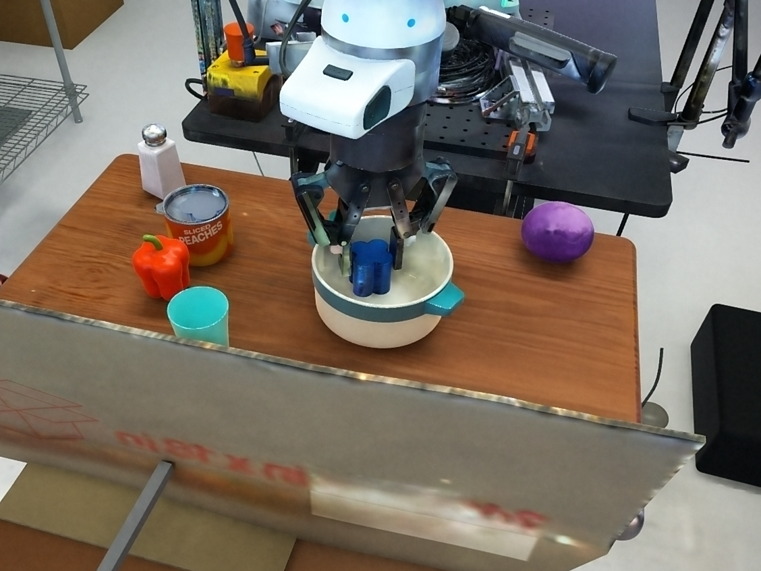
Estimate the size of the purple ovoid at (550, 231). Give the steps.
Actual size ≈ 6.9 cm
Opposite edges: (520, 231), (594, 231)
Apparent size = 594 - 520 = 74 px
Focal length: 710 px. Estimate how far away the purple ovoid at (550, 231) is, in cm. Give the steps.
Distance = focal length * actual size / apparent size = 710 * 6.9 / 74 = 66.2 cm
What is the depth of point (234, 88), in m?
0.890
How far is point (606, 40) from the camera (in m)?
1.088
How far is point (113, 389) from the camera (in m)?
0.491
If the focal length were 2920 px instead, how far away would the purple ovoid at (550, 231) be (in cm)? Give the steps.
Distance = focal length * actual size / apparent size = 2920 * 6.9 / 74 = 272.3 cm
